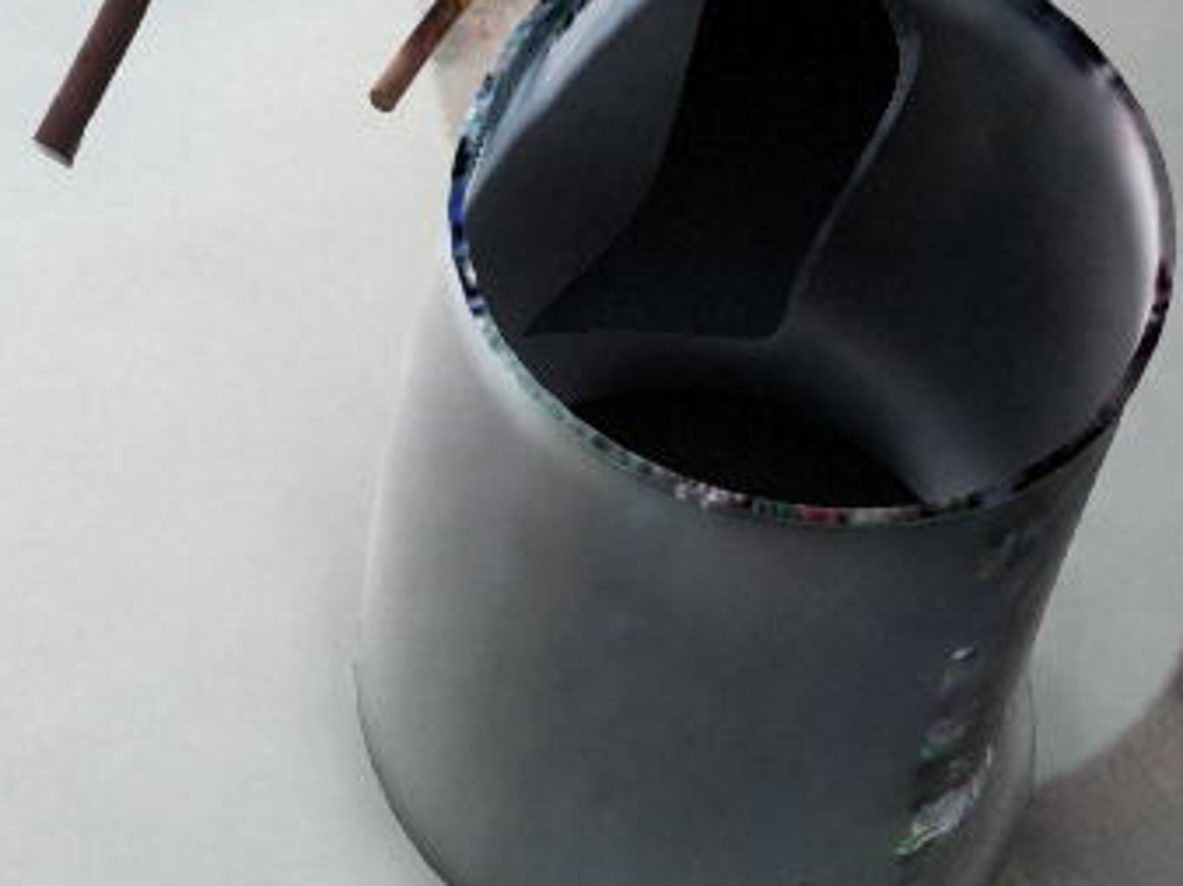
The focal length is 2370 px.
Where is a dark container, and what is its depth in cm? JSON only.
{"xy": [729, 478], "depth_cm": 31.7}
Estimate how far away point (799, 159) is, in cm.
25.0
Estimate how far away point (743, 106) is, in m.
0.250
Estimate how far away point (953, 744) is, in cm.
23.7
